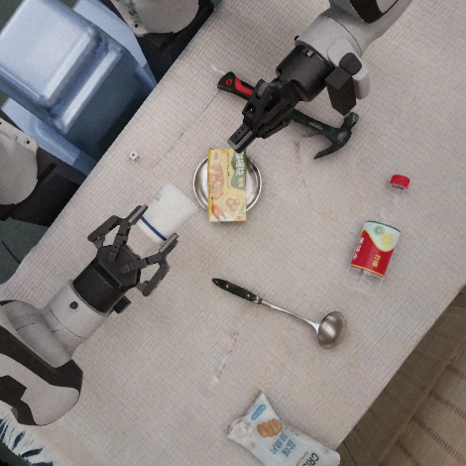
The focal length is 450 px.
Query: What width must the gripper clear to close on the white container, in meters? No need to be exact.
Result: 0.06 metres
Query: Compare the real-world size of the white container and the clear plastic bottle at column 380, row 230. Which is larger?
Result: the clear plastic bottle
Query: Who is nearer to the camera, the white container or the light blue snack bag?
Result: the white container
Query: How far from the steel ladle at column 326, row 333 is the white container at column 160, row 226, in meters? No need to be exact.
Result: 0.39 metres
